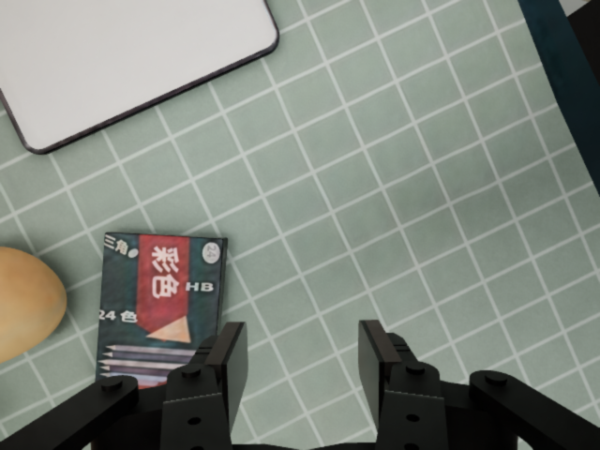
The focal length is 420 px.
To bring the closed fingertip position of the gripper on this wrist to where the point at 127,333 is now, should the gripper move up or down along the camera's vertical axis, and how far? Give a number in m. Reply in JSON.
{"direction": "down", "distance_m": 0.039}

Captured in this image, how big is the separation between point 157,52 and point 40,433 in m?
0.307

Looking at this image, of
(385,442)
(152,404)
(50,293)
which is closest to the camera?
(385,442)

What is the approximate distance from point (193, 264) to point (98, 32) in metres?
0.196

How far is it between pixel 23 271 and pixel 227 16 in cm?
24.0

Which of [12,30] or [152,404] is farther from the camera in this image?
[12,30]

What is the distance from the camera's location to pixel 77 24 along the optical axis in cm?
32.5

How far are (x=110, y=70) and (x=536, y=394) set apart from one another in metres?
0.347

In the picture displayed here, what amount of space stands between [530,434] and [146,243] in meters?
0.292

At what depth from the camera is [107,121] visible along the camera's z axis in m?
0.328

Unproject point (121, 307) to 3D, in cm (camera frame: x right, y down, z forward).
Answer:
(-13.9, 6.4, 32.5)

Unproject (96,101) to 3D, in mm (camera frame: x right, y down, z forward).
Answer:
(-160, -97, 328)

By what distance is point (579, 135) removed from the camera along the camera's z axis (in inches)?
13.53

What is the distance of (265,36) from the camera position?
0.329m

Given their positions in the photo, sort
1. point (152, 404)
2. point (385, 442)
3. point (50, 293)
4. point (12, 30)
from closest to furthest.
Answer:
point (385, 442) → point (152, 404) → point (50, 293) → point (12, 30)

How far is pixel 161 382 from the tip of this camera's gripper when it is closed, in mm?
224

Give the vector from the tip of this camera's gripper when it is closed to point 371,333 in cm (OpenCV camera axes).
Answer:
(2.2, -1.0, -1.2)

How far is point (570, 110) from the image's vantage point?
34.3cm

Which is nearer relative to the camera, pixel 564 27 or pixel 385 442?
pixel 385 442

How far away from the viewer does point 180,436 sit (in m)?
0.075

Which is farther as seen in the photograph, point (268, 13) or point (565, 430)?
point (268, 13)

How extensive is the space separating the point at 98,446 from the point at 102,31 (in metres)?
0.323

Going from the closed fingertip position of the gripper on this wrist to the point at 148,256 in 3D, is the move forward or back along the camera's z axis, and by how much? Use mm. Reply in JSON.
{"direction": "forward", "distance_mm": 175}

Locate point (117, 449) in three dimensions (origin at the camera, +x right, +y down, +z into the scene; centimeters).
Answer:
(-4.3, 5.3, 9.9)

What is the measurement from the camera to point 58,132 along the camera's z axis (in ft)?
1.078

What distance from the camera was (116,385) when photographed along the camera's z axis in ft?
0.331

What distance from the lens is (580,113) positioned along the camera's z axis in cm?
34.3
